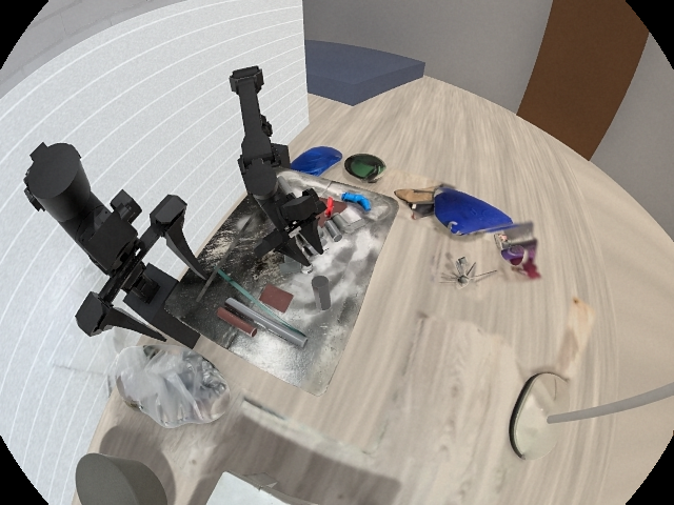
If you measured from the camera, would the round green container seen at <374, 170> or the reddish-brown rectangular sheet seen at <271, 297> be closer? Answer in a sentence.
Between the reddish-brown rectangular sheet seen at <271, 297> and the round green container seen at <374, 170>, the nearer to the camera turns out to be the reddish-brown rectangular sheet.

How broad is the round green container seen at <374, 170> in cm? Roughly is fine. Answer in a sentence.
The width of the round green container seen at <374, 170> is 19 centimeters.

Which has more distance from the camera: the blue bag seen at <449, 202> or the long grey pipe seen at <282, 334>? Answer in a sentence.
Between the long grey pipe seen at <282, 334> and the blue bag seen at <449, 202>, the one lying at greater depth is the blue bag.

